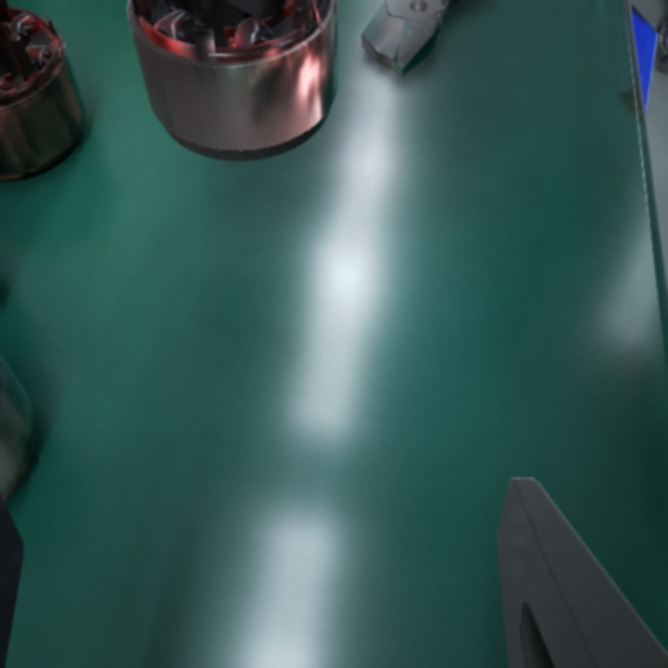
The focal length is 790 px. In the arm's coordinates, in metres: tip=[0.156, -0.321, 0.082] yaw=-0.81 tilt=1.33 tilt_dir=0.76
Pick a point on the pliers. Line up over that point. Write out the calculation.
Pliers: at (407, 45)
Where the gripper would land: (286, 646)
Gap right in the image ≈ 0.037 m
Gap up in the image ≈ 0.203 m
Image right, in the arm's axes = (cos(yaw), sin(yaw)) = (cos(-0.81), sin(-0.81)) = (0.689, -0.724)
Image up, in the arm's axes = (-sin(yaw), cos(yaw)) = (0.724, 0.689)
Move = gap right × image right + gap up × image up = 0.037 × (0.689, -0.724) + 0.203 × (0.724, 0.689) = (0.172, 0.113) m
New position = tip + move = (0.156, -0.321) + (0.172, 0.113) = (0.328, -0.208) m
Length of the move = √(0.172² + 0.113²) = 0.206 m
Lined up before the move (within 0.02 m)? 0.206 ≥ 0.02, so no
